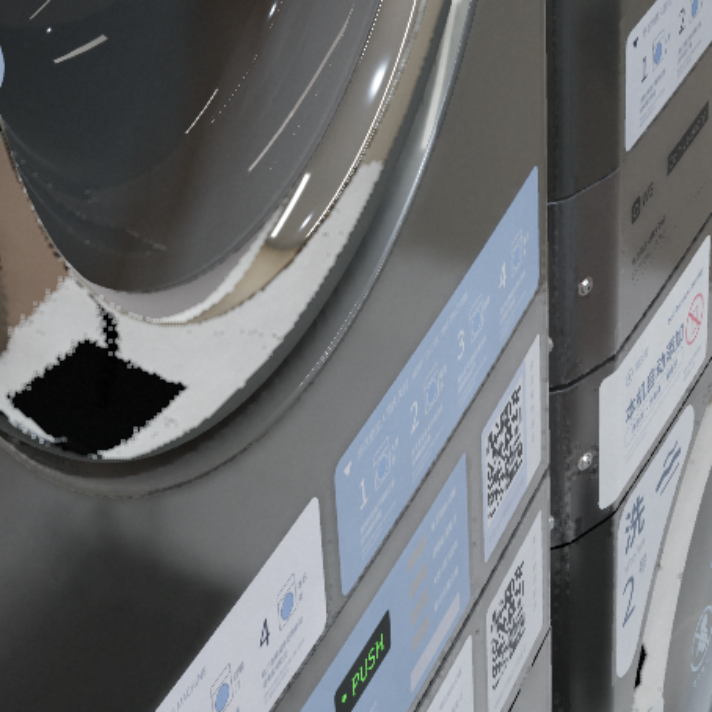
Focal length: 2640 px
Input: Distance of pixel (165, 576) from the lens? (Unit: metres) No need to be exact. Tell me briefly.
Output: 1.1 m or so.
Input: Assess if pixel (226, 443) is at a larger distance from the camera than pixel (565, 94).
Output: No
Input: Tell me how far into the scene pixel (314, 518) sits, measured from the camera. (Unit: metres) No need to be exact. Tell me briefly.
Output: It's about 1.2 m away.
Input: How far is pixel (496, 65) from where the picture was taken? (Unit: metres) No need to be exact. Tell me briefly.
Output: Its depth is about 1.3 m.
